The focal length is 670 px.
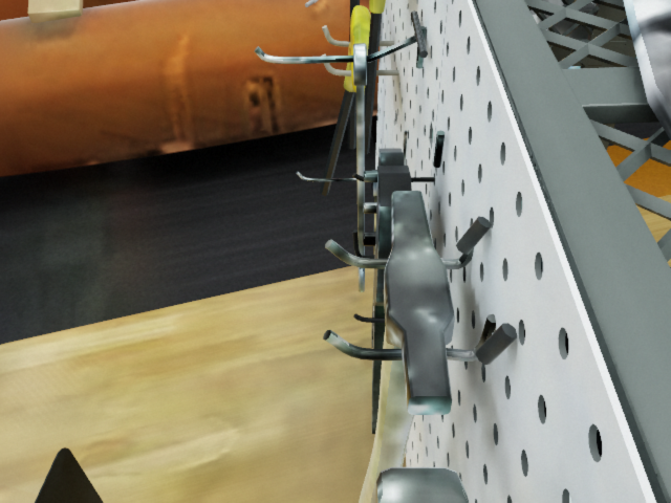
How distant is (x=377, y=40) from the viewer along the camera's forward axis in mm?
484

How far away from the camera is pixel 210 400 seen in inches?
24.40

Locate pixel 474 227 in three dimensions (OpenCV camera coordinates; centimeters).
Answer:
(4.7, -0.8, 22.5)

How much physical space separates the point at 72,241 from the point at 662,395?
1.973m

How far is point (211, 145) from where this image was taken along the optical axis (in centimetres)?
195.2

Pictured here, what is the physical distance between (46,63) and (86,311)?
673mm

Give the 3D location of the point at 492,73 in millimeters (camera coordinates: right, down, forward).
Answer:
(52, -59, 220)

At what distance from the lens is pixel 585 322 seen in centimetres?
13.7

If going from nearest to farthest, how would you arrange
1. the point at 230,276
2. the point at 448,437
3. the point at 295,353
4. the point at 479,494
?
the point at 479,494 < the point at 448,437 < the point at 295,353 < the point at 230,276

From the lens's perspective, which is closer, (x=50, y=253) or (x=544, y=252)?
(x=544, y=252)

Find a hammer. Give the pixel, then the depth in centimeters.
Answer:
(421, 386), 20.2 centimeters

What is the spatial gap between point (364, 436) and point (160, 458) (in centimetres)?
17.7

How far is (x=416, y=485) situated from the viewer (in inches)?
6.18

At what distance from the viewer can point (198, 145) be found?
194.2cm

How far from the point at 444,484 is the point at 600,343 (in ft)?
0.162

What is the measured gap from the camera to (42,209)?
2046mm

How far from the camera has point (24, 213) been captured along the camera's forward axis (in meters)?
2.034

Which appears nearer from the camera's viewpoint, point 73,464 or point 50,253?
point 73,464
